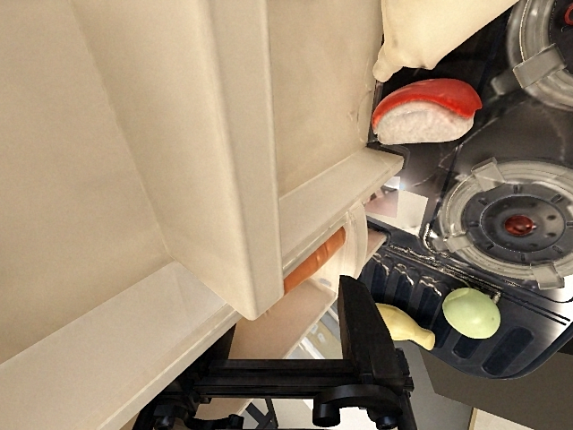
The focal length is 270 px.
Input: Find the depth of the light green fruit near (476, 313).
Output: Roughly 0.173 metres from the viewpoint.
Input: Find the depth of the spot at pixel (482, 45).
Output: Roughly 0.132 metres from the viewpoint.
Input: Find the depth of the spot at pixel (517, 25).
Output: Roughly 0.119 metres from the viewpoint.
